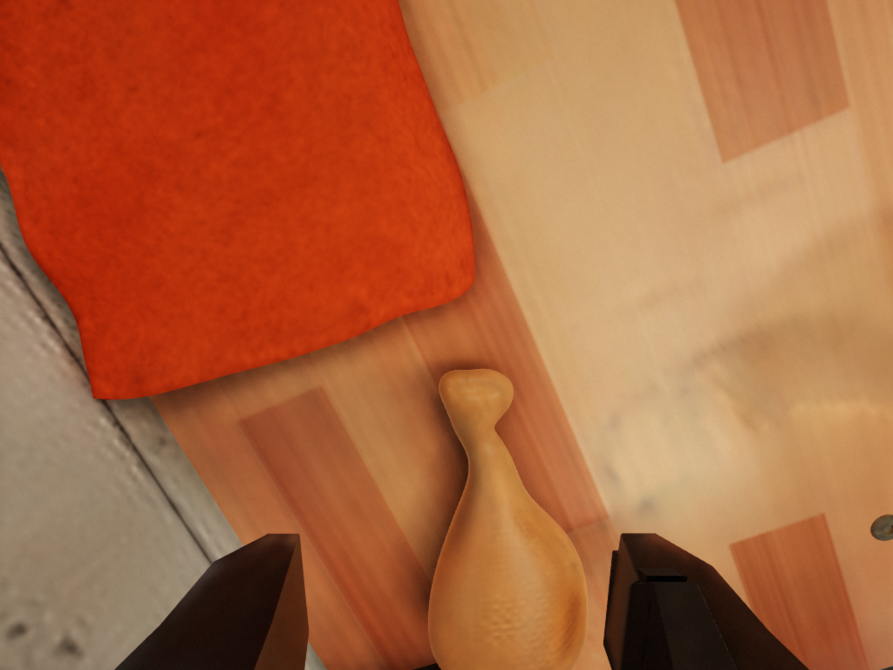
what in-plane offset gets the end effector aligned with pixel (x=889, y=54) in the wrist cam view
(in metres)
Right: 0.100 m; up: 0.098 m.
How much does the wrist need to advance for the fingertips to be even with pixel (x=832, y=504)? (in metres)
0.060 m.
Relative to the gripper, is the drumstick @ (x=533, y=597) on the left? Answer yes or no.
No.
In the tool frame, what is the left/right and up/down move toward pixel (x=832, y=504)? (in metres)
Right: 0.112 m; down: 0.022 m.
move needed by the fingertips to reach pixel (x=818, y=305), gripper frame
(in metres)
Right: 0.096 m; up: 0.039 m; forward: 0.060 m.
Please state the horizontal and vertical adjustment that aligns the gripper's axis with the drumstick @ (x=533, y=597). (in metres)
Right: 0.020 m; down: 0.032 m.
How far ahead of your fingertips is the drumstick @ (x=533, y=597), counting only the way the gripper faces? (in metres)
0.036 m.
